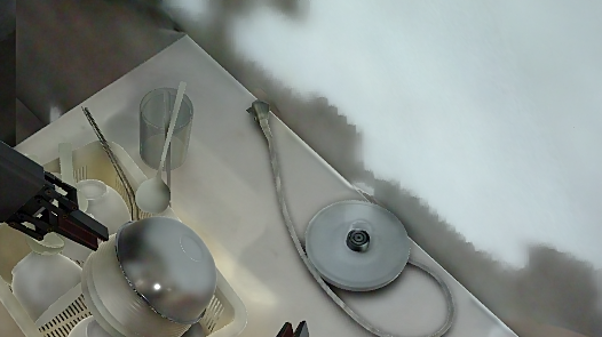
Would a 1 foot slot accommodate the steel bowl @ (157,270) widthwise? (Y/N)
Y
At what distance from the camera does the steel bowl @ (157,270) appear (feet)?
9.6
